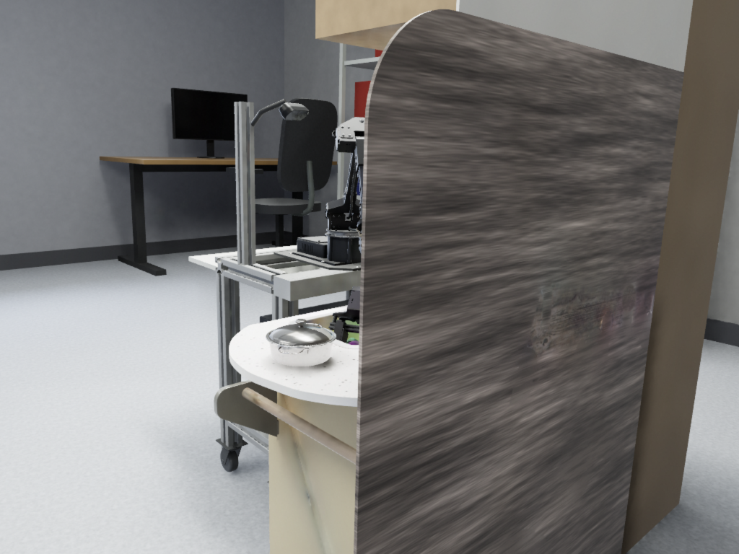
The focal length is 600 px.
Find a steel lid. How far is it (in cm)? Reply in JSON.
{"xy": [290, 332], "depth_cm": 82.4}
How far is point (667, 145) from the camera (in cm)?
107.7
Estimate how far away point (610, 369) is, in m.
1.08
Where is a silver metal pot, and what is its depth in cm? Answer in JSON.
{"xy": [316, 351], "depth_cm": 81.3}
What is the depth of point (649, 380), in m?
1.21
